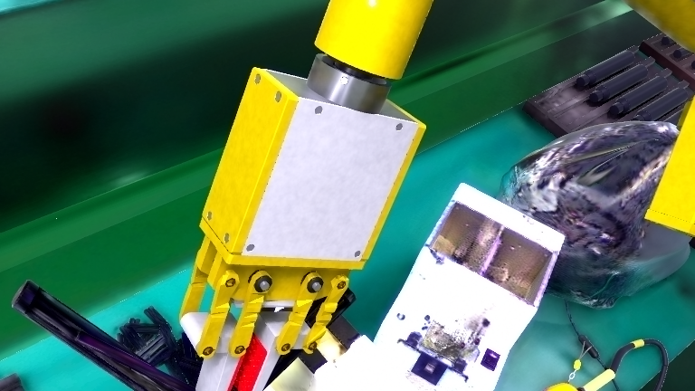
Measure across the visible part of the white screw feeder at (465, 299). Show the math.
Real size ~ 12.0 cm
Edges: (411, 270), (523, 330)
Size in the image = sqrt((523 - 411)**2 + (330 - 270)**2) = 127 px
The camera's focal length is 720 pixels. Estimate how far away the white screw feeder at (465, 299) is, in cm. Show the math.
Distance from the camera = focal length * real size / size in the image = 720 * 12.0 / 127 = 68.0 cm
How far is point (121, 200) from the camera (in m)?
0.845
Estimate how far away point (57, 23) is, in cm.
103.3
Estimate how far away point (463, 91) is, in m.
1.139
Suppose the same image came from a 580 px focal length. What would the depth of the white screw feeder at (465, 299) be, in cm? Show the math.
Distance from the camera = focal length * real size / size in the image = 580 * 12.0 / 127 = 54.8 cm
